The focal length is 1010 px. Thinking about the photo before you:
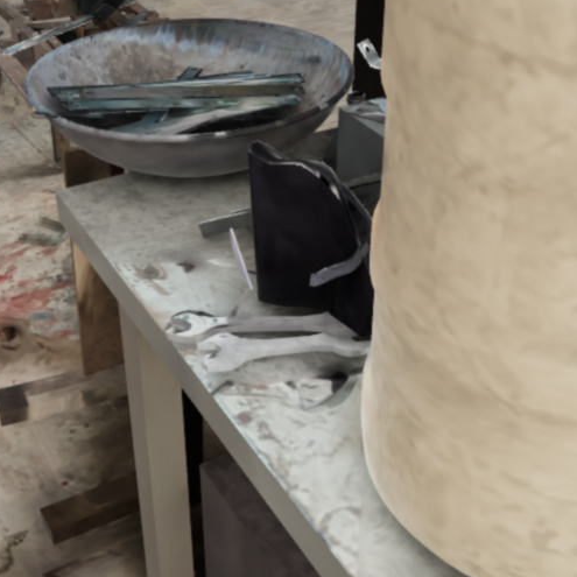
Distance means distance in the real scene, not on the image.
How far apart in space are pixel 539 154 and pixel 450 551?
0.262 meters

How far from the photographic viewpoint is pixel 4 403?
1.728 metres

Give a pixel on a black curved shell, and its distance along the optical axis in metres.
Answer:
(286, 206), 0.818 metres

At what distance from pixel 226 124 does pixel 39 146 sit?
5.247 feet

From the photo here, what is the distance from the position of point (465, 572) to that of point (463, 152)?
0.267 m

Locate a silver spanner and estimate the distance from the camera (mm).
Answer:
(198,329), 803 mm

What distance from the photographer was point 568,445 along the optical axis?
1.670 feet

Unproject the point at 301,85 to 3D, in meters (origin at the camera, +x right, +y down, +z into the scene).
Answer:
(0.014, -0.224, 1.113)

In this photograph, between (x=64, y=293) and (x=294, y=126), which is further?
(x=64, y=293)

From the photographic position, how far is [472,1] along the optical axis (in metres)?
0.423

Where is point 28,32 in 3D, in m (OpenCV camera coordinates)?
(-0.360, -0.355, 1.396)

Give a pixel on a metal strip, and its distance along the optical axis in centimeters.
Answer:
(253, 89), 109.2 centimeters

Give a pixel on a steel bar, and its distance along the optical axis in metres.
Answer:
(246, 216), 0.915 metres

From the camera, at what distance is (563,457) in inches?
20.23

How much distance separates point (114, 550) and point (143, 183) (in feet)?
2.291

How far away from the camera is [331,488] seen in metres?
0.672

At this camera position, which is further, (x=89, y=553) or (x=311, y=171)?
(x=89, y=553)

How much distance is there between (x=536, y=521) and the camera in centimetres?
54.3

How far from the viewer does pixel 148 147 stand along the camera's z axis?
0.934 meters

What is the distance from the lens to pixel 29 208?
2.348 metres

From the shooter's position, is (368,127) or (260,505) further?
(260,505)
